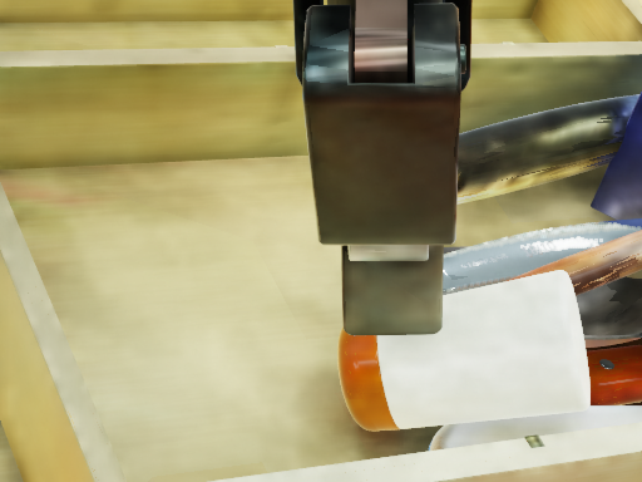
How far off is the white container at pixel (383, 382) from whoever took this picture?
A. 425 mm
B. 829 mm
A
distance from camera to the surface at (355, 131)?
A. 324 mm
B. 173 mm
A
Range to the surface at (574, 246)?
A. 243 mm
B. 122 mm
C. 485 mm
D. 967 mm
C
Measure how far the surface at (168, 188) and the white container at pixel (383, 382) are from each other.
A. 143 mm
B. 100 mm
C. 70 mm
B
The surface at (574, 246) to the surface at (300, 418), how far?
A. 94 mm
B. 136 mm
A
